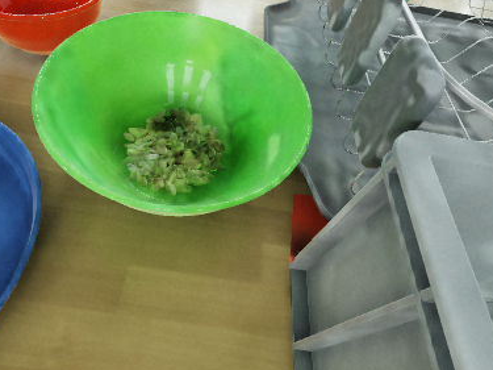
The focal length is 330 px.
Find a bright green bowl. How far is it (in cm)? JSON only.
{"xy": [237, 74], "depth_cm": 25.3}
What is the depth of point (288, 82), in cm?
22.2
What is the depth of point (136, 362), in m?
0.165
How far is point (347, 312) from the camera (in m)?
0.149
